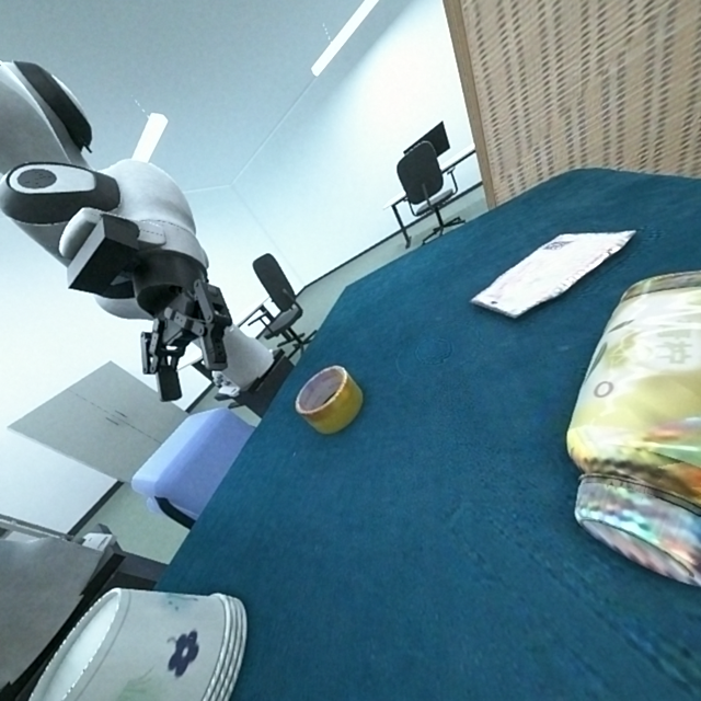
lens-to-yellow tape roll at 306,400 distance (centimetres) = 35
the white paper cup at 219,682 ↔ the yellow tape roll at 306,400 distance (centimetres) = 25
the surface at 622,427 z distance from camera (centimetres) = 11
